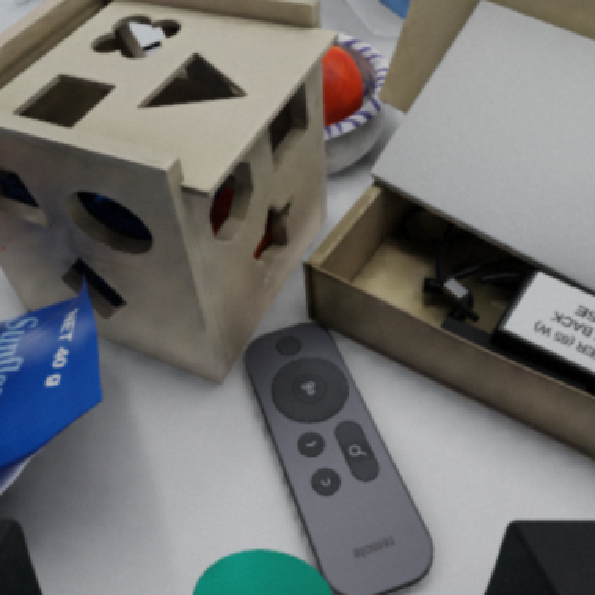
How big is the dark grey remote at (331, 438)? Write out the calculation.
Physical span: about 14.2 cm
Edges: (289, 326), (390, 594)
Apparent span = sqrt((390 - 289)^2 + (594 - 326)^2) = 286 px
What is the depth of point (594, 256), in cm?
31.6
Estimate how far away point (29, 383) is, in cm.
23.7
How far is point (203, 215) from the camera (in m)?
0.27
